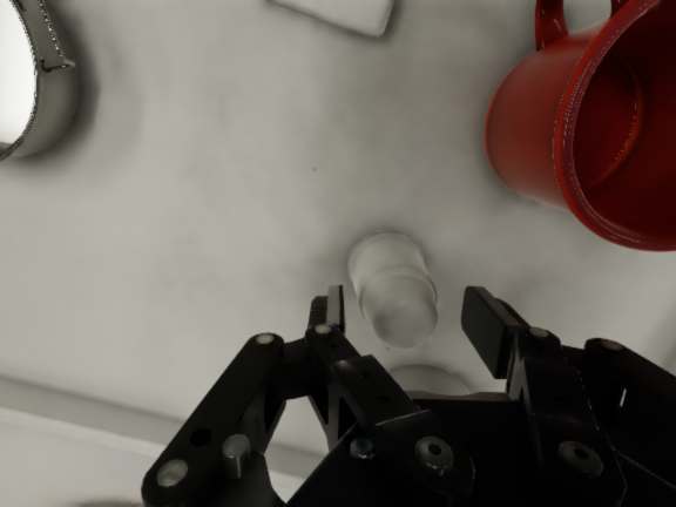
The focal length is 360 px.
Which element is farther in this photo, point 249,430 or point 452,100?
point 452,100

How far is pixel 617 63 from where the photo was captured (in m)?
0.190

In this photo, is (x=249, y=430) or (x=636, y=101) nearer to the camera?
(x=249, y=430)

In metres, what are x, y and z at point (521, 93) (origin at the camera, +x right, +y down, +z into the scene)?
(0.079, -0.069, 0.161)

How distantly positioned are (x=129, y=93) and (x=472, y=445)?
0.720 feet

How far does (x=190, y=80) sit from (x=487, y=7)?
15.4 centimetres

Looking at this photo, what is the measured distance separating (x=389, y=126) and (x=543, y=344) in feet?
0.432

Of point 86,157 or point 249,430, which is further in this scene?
point 86,157

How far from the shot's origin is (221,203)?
20.9 cm

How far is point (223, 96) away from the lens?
191 mm

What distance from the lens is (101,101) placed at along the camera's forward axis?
7.49 inches

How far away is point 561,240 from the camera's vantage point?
0.721 feet

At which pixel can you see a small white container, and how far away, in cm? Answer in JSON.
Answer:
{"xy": [385, 291], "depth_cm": 15.8}

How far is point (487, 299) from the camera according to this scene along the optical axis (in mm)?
147

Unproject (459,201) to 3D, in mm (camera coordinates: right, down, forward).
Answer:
(69, -30, 211)

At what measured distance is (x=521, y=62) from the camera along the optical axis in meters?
0.182

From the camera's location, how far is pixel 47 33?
0.163 meters

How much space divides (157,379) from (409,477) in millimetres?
237
